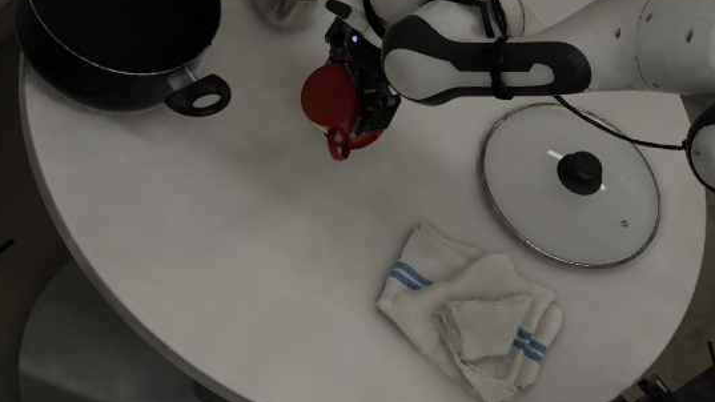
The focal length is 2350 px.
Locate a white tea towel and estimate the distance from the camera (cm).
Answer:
(464,325), 281.6 cm

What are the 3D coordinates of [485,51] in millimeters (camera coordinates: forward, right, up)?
(2466, 133, 156)

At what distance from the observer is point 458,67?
8.191ft

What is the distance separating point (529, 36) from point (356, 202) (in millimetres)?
502

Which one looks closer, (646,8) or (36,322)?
(646,8)

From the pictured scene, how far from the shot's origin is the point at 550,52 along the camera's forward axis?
2430 millimetres

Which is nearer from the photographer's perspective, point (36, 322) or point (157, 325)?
point (157, 325)

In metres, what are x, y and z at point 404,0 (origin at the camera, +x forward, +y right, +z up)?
(2.610, 0.051, 0.222)

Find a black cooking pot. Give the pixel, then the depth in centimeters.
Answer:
[131, 48], 290.4 centimeters

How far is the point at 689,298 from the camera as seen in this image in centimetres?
299.3

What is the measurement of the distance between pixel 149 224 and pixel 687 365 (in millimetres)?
1407

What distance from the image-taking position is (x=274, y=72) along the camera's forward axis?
9.720 ft

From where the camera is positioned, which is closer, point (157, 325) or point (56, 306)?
point (157, 325)

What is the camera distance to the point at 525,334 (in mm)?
2864

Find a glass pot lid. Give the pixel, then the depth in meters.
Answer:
[571, 201], 2.971 meters

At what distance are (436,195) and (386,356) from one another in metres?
0.255

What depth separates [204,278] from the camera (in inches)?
108.67

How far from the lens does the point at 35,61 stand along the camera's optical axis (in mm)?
2794

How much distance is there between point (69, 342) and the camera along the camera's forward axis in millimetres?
3507

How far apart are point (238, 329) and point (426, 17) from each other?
45.3cm
